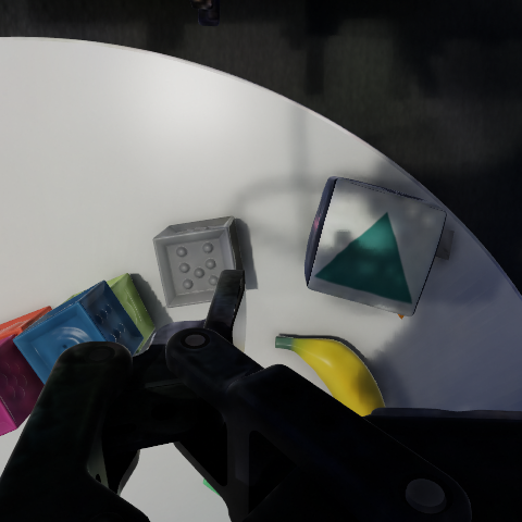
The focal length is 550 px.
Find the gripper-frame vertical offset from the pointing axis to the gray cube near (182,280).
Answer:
Down: 9.8 centimetres
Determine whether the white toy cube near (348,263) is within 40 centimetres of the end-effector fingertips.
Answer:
Yes
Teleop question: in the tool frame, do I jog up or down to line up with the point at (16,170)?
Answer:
Down
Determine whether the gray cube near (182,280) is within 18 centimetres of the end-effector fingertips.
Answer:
No
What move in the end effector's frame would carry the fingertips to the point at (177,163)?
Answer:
Left: 11.8 centimetres; down: 2.5 centimetres; forward: 27.3 centimetres
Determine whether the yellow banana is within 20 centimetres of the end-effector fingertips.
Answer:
No
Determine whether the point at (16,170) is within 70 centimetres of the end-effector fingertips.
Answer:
Yes
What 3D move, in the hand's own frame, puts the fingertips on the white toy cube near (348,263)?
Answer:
Right: 1.1 centimetres; down: 7.2 centimetres; forward: 18.4 centimetres
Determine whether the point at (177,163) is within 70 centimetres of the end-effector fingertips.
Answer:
Yes
